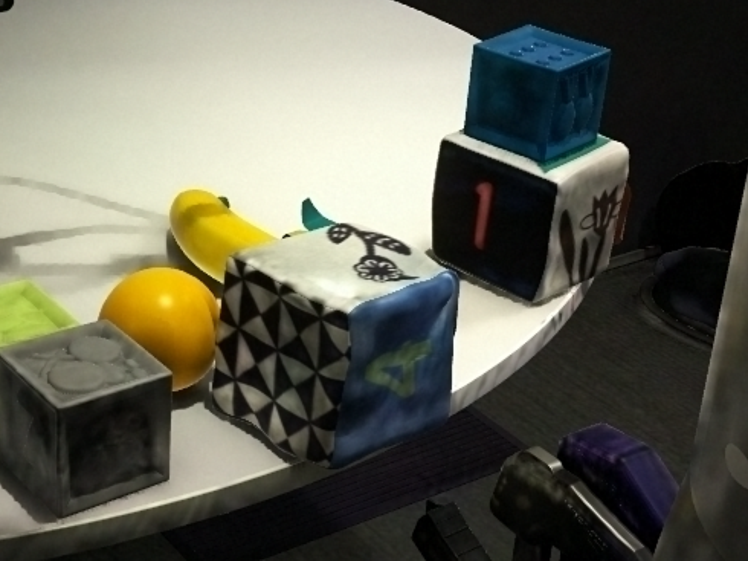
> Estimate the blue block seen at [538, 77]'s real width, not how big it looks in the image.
The blue block seen at [538, 77]: about 7.7 centimetres.
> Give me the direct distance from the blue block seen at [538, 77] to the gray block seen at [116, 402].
The distance is about 30.2 centimetres.
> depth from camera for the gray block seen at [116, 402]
Approximately 62.8 centimetres.
